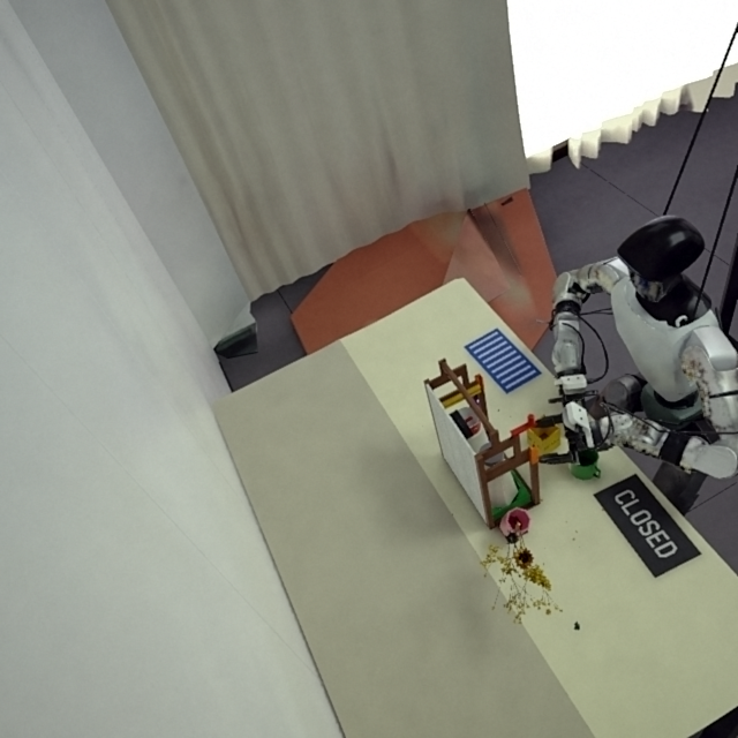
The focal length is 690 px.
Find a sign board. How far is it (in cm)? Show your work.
Pixel: (656, 521)
Edges: (616, 483), (678, 566)
Span in pixels = sqrt((678 - 616)^2 + (566 - 483)^2) = 104 px
True span: about 20.0 cm
Depth = focal length * true span / span in pixels = 690 * 20.0 / 104 = 132.7 cm
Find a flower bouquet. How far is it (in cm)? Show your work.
Pixel: (522, 560)
Edges: (500, 569), (532, 553)
Span in pixels = sqrt((532 - 500)^2 + (569 - 553)^2) = 36 px
True span: about 6.4 cm
Depth = focal length * true span / span in pixels = 690 * 6.4 / 36 = 122.7 cm
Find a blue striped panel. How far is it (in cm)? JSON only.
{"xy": [494, 360], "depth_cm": 172.9}
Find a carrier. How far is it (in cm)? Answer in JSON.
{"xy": [473, 481], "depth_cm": 137.1}
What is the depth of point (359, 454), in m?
1.64
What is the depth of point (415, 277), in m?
3.10
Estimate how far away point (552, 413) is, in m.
1.60
